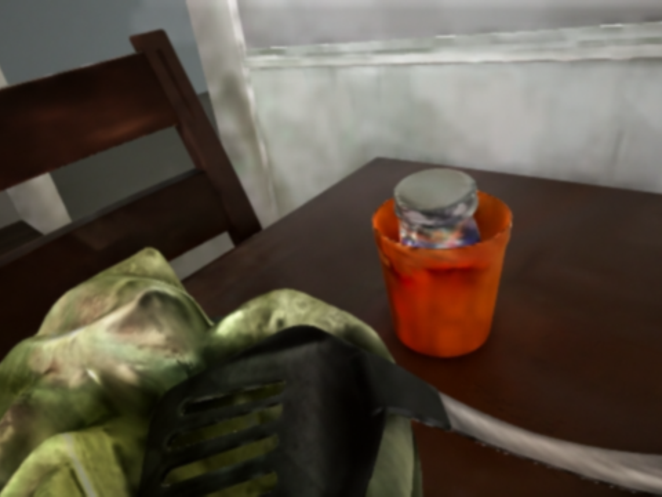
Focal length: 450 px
Query: Range to the orange cup at (450, 297)? Use centimeters. Return JSON.
Result: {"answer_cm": 25}
Query: What's the distance from my viewpoint to point (226, 72)? Use centimeters. Return JSON.
Result: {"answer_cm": 74}
Query: depth check: point (29, 343) vs point (570, 240), which is farther
Return JSON.
Result: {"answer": "point (570, 240)"}
Query: Check the photo: how much farther is point (286, 130) than point (510, 478)? Use centimeters. Return JSON.
Result: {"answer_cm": 51}
Query: What is the depth value of point (477, 82)? Use centimeters. Return JSON.
Result: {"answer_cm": 50}
